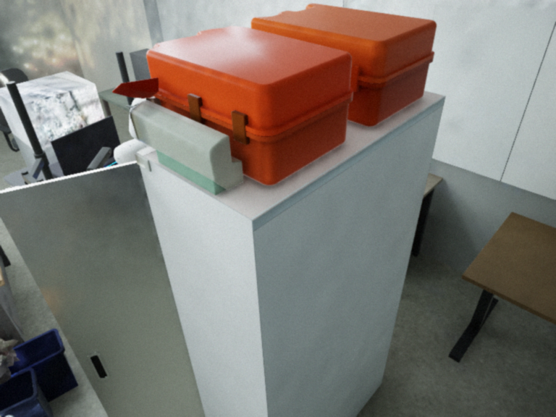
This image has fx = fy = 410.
<question>Along the viewing direction, how far away is the spot at (318, 387)? Roughly is fine.</question>
<answer>Estimated at 1.6 m.</answer>
<question>The grey-green block at (176, 132) closer than 2 m to the lens?</question>
<answer>yes</answer>
<question>Relative to the camera, is the spot at (551, 243) nearer than the orange case at (289, 128)?</question>
<answer>no</answer>
<question>For the log: distance between the orange case at (289, 128) and the grey-green block at (176, 132)? Roughly is fine.</question>
<answer>Around 0.3 m.</answer>
<question>Along the viewing direction, how far away is the spot at (92, 314)? Roughly is fine.</question>
<answer>About 1.4 m from the camera.</answer>
<question>Let me know the depth of the spot at (362, 174). Roughly is fine.</question>
<answer>It's about 1.2 m away.</answer>
